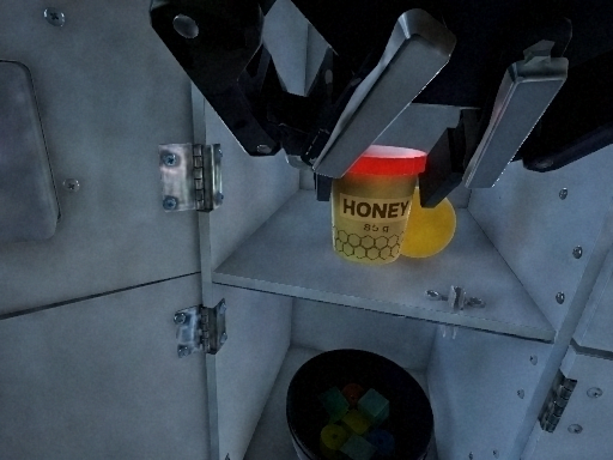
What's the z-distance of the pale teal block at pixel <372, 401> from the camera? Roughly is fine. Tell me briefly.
Depth: 44 centimetres.
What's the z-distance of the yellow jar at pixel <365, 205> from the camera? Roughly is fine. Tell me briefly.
Depth: 16 centimetres.
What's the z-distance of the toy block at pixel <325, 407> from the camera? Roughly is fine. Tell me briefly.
Depth: 45 centimetres.
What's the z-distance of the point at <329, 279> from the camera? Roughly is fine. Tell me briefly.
Depth: 26 centimetres.
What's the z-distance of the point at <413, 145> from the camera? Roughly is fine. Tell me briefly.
Depth: 45 centimetres.
